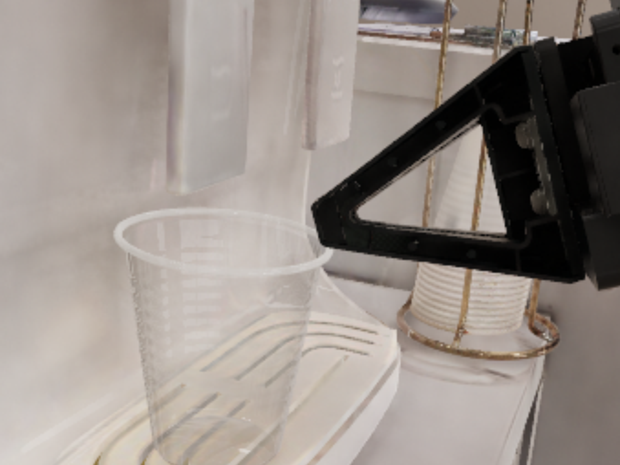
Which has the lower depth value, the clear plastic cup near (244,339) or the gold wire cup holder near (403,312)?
the clear plastic cup
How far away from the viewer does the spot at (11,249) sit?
about 0.295 m
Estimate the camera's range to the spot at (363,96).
about 0.582 m
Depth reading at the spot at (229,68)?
about 0.280 m
